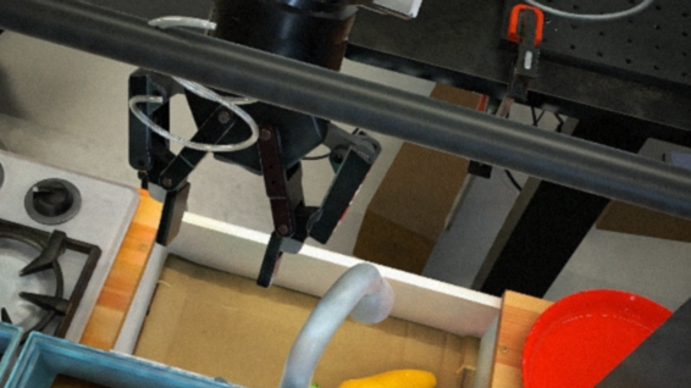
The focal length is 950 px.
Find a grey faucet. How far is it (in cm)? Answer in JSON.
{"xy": [365, 305], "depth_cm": 67.2}
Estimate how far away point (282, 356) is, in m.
0.911
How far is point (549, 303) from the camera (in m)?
0.871
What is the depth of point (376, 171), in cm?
162.8
